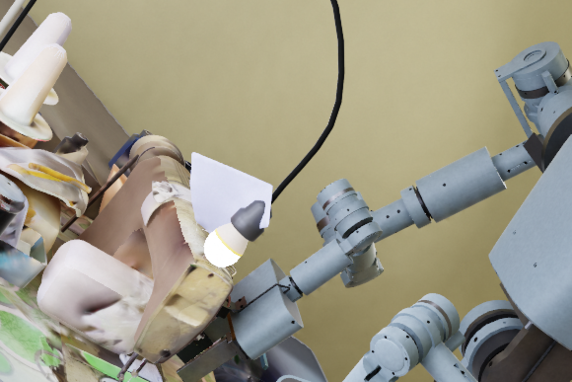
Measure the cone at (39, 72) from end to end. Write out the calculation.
Real size ~ 11.9 cm
Edge pixels: (9, 118), (58, 44)
Apparent size = sqrt((58 - 9)**2 + (118 - 44)**2) = 89 px
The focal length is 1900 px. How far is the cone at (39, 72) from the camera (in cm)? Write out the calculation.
Distance = focal length * real size / apparent size = 1900 * 11.9 / 89 = 254.0 cm
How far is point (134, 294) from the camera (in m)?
2.647
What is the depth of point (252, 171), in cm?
369.1
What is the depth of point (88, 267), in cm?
262.0
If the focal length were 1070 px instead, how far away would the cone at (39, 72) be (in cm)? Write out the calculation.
Distance = focal length * real size / apparent size = 1070 * 11.9 / 89 = 143.1 cm
